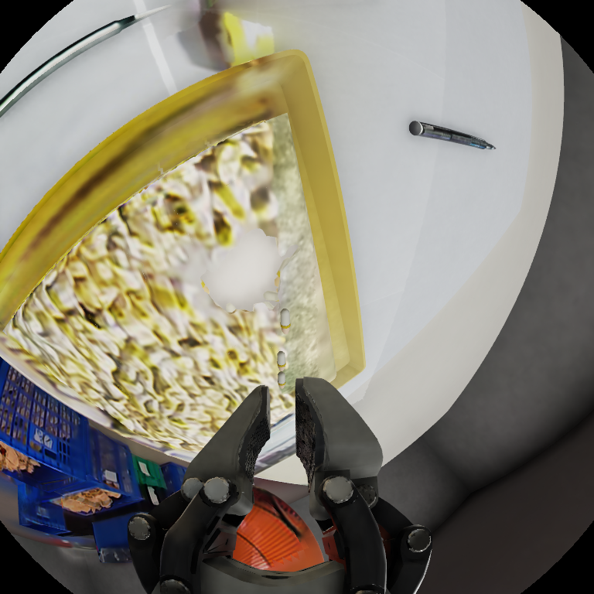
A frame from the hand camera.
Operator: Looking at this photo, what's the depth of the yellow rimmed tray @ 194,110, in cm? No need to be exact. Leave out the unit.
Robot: 7
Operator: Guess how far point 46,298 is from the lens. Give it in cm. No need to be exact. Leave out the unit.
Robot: 7
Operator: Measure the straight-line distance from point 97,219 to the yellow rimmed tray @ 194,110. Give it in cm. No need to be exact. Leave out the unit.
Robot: 6
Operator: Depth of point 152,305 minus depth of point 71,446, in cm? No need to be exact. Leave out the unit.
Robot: -61
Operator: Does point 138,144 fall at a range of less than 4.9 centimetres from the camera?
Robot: No.
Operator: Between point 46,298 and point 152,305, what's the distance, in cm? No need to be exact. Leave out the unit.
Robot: 5
